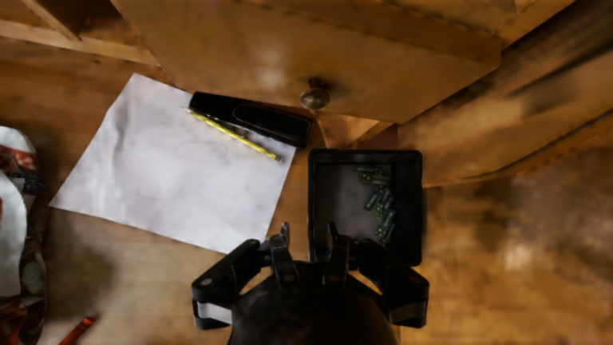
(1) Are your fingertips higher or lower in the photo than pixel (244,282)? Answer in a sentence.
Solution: The fingertips are higher in the photo.
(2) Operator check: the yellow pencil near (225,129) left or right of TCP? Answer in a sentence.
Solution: I'm going with left.
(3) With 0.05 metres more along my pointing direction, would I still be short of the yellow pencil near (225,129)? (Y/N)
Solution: Y
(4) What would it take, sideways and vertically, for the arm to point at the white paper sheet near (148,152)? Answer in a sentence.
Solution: Correction is 0.239 metres to the left and 0.085 metres up.
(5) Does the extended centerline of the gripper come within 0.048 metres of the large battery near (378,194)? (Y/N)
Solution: N
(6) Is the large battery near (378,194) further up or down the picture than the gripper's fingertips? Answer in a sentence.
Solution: The large battery near (378,194) is further up in the picture.
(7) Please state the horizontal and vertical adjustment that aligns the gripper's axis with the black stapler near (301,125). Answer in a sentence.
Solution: Move 0.011 metres to the left and 0.127 metres up to align with the black stapler.
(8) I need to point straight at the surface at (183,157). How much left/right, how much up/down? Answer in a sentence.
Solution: Jog 0.192 metres to the left and 0.077 metres up.
